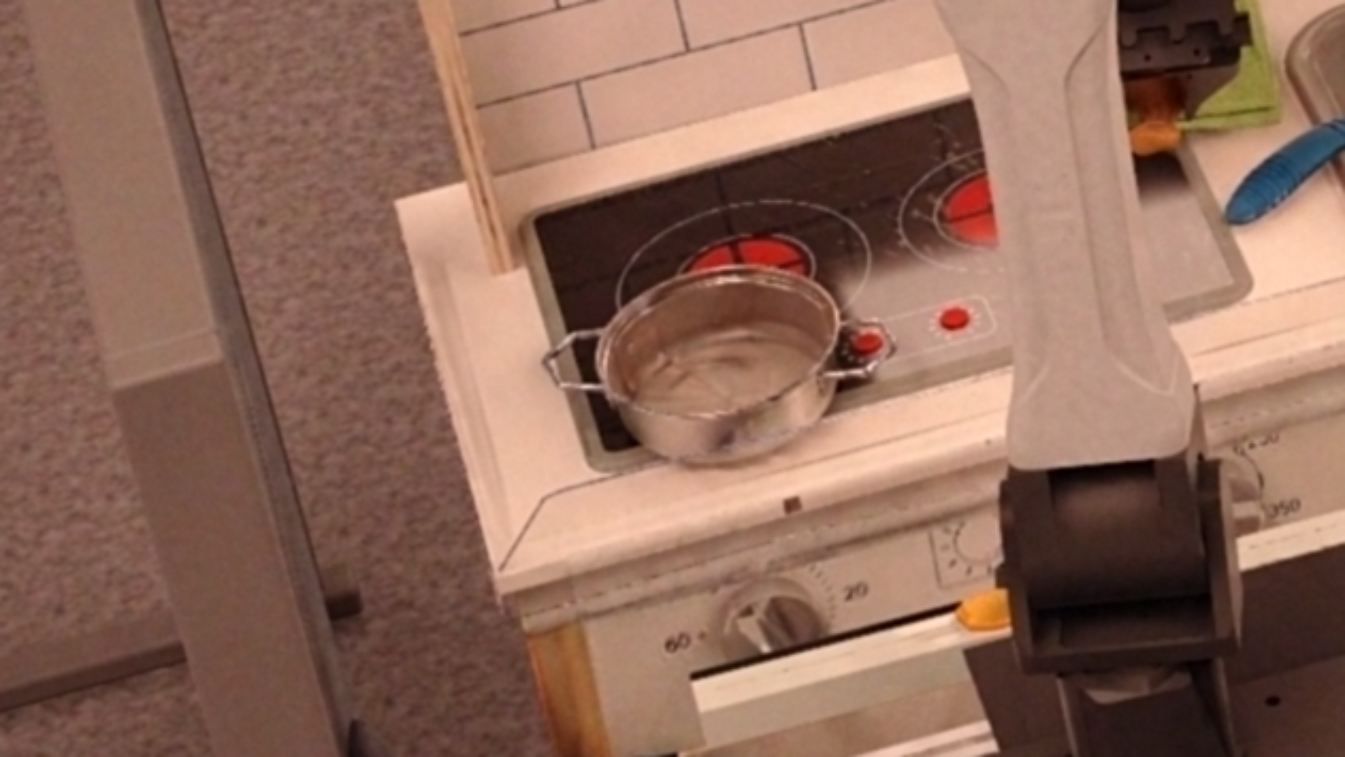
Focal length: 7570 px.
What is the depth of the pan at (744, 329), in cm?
307.9
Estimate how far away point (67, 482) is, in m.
4.229
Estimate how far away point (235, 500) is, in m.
2.794
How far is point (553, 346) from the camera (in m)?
3.135
